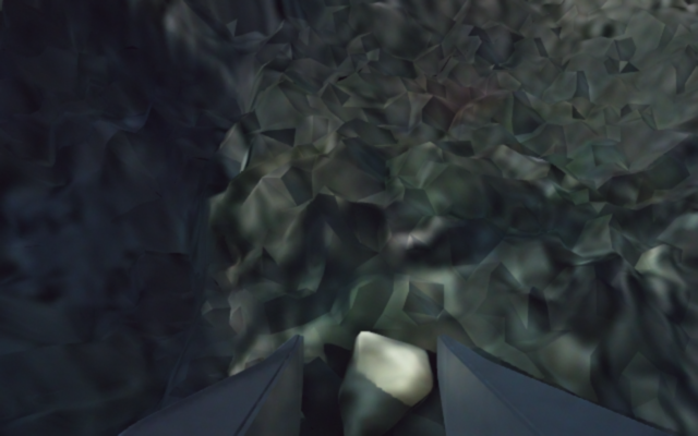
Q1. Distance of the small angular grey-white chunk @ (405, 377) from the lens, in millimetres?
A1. 141

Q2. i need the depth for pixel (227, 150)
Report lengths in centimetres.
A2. 22.0

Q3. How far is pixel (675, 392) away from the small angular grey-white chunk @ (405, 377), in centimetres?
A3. 8.7

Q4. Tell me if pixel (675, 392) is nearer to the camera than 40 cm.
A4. yep

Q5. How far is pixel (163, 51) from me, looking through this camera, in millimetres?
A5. 249

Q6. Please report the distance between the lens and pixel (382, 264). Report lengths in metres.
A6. 0.174

